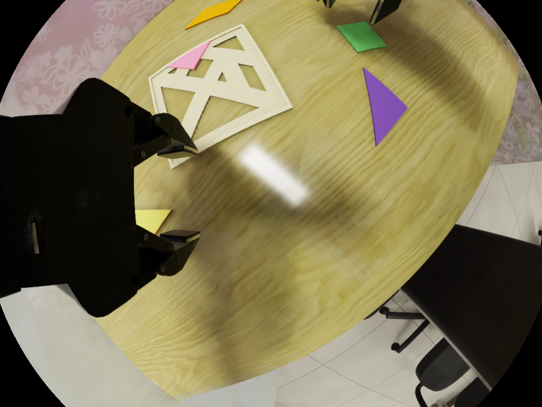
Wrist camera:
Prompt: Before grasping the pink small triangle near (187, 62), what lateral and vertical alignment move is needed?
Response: Approximately 2.5 cm to the left and 14.8 cm up.

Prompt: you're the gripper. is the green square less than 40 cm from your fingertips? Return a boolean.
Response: true

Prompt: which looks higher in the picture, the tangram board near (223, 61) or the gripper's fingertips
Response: The tangram board near (223, 61) is higher in the picture.

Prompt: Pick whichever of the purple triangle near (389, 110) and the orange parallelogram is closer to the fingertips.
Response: Closest is the purple triangle.

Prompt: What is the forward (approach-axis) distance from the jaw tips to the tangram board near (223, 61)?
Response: I'd say 2.0 cm.

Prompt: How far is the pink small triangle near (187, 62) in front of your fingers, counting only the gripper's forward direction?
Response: 1.8 cm more.

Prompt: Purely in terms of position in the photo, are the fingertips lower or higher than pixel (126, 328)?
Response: In the photo, the fingertips appear higher than pixel (126, 328).

